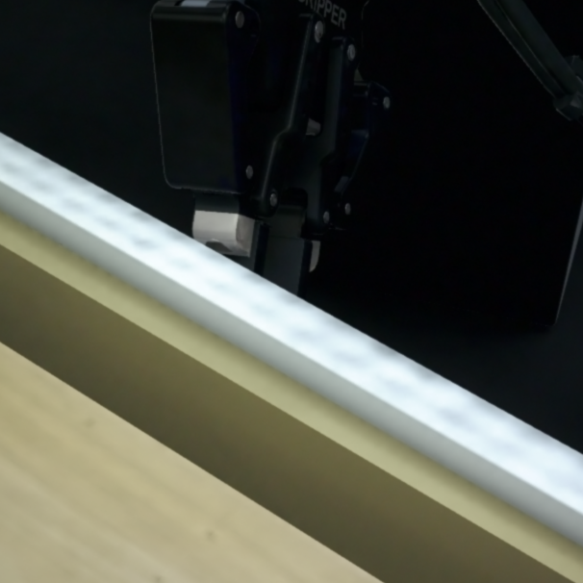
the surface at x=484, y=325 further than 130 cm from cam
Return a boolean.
True
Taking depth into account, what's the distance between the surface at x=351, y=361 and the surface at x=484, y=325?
Approx. 130.5 cm.
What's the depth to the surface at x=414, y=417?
Approx. 42.4 cm.
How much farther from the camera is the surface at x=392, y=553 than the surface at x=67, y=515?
Approx. 11.4 cm.
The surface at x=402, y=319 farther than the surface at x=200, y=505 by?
Approx. 140.0 cm.
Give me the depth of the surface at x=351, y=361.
Approx. 43.8 cm.
